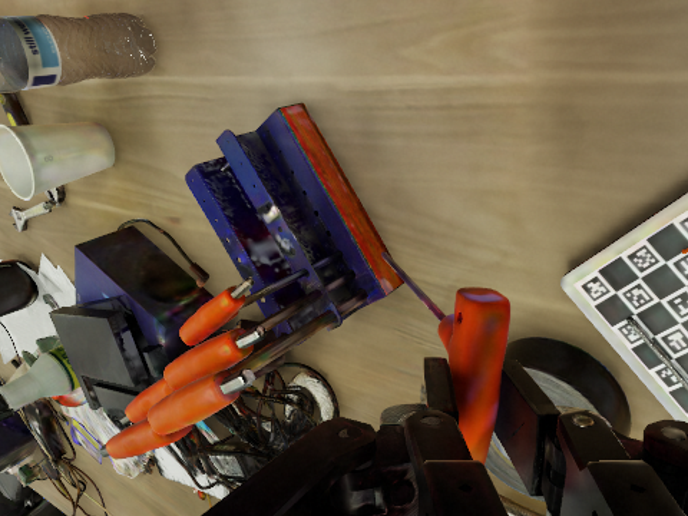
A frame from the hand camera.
The estimated depth of the orange handled hex drivers @ (175, 409) from the camera is 33.8 centimeters.
The black box @ (115, 386) sits 72.3 centimeters from the camera.
Comparing the small water bottle @ (85, 45) and pixel (467, 390), the more distant object is the small water bottle @ (85, 45).
